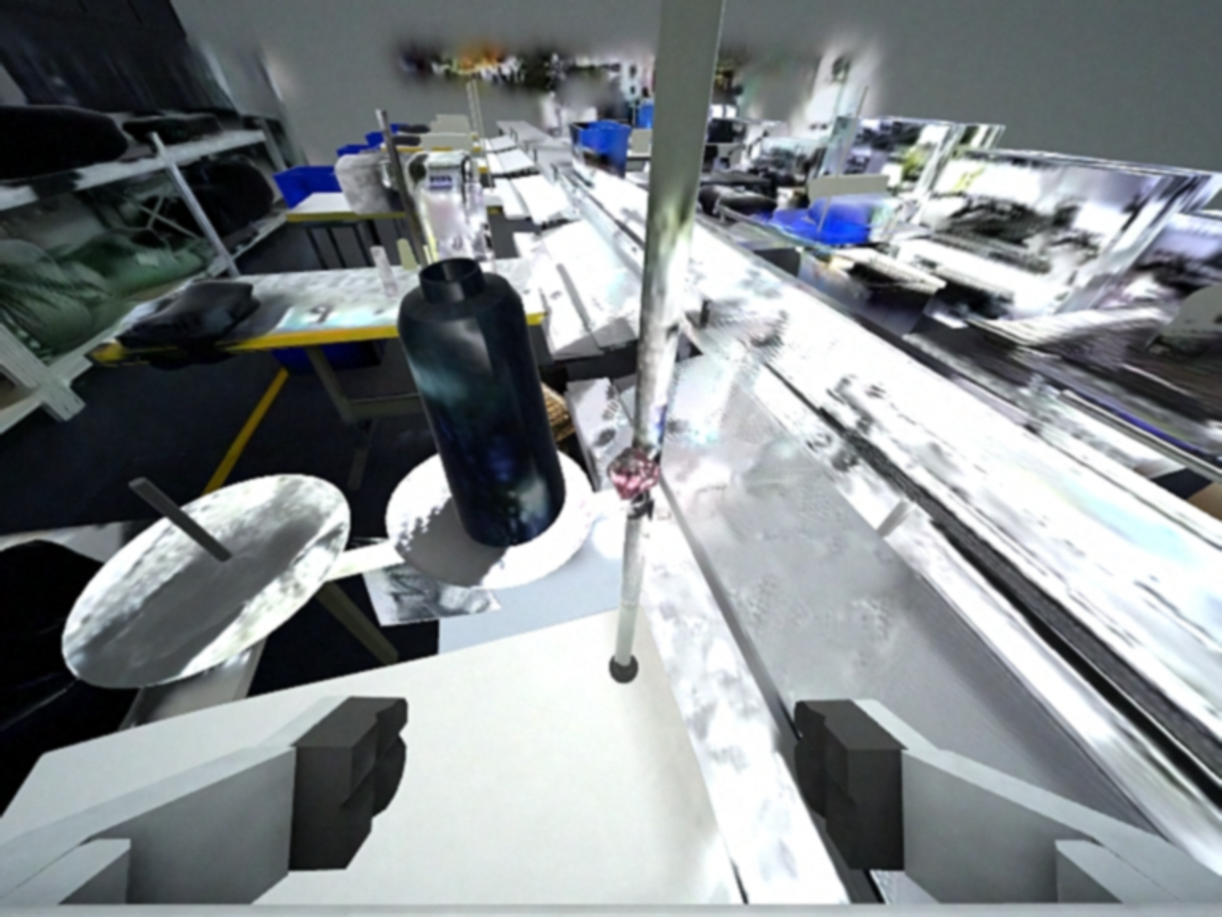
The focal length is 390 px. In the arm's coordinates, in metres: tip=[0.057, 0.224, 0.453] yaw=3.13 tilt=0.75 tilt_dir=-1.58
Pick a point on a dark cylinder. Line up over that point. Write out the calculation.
Dark cylinder: pixel (509, 424)
Where the gripper would land: (602, 848)
Error right in the image ~ -0.042 m
Error up in the image ~ 0.119 m
Image right, in the arm's axes = (cos(yaw), sin(yaw)) = (cos(3.13), sin(3.13)) = (-1.000, 0.012)
Image up, in the arm's axes = (-sin(yaw), cos(yaw)) = (-0.012, -1.000)
Move = error right * image right + error up * image up = -0.042 * (-1.000, 0.012) + 0.119 * (-0.012, -1.000) = (0.041, -0.120) m
New position = tip + move = (0.057, 0.224) + (0.041, -0.120) = (0.098, 0.104) m
Length of the move = sqrt(0.041**2 + (-0.120)**2) = 0.127 m
Lined up before moving (within 0.02 m)? 0.127 >= 0.02, so no
